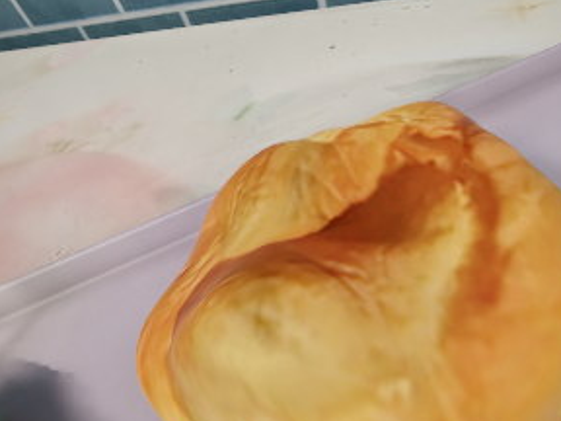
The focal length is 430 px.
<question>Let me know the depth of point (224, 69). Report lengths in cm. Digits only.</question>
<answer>24.6</answer>
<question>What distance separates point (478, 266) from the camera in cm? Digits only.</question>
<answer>6.3</answer>
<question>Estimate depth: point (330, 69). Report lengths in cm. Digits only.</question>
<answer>21.0</answer>
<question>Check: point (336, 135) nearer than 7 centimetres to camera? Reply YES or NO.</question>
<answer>NO</answer>
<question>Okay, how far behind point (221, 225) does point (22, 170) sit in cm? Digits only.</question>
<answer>14.1</answer>
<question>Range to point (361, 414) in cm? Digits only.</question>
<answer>5.7</answer>
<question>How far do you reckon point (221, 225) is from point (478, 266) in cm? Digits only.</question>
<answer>5.0</answer>
